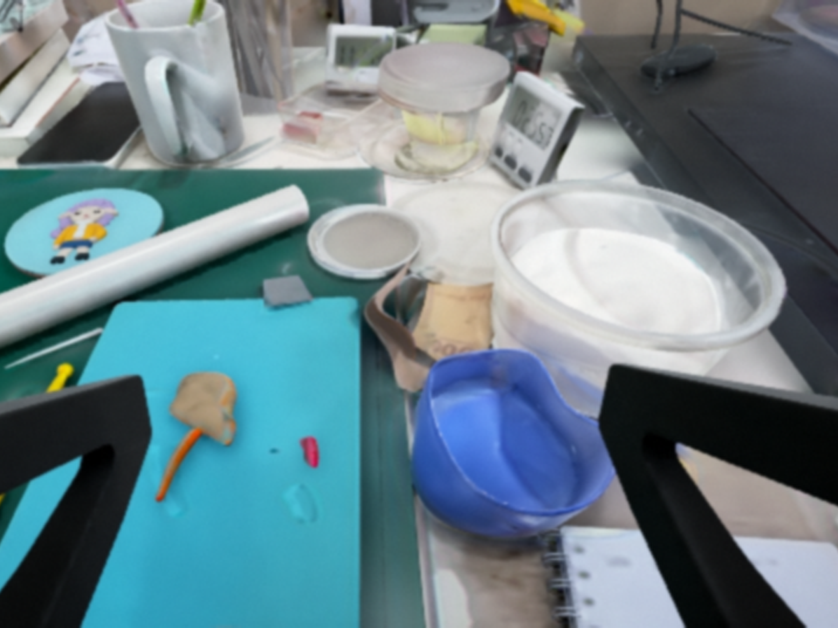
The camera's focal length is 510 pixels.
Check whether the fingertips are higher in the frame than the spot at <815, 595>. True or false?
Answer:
True
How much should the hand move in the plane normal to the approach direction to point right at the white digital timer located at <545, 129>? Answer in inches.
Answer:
Right 4.9 in and up 1.5 in
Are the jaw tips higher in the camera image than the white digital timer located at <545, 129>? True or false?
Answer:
False
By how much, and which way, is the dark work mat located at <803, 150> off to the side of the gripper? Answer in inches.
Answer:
Right 12.3 in
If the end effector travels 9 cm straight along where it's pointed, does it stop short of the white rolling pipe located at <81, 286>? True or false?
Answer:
True
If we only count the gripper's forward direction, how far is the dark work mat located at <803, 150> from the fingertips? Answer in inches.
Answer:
11.5 in
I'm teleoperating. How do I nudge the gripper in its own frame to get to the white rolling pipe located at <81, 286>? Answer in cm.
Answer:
Left 15.0 cm, down 3.6 cm and forward 16.9 cm
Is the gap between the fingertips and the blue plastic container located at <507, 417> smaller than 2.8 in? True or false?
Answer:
False
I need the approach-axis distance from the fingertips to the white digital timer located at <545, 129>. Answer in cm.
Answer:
28.4 cm
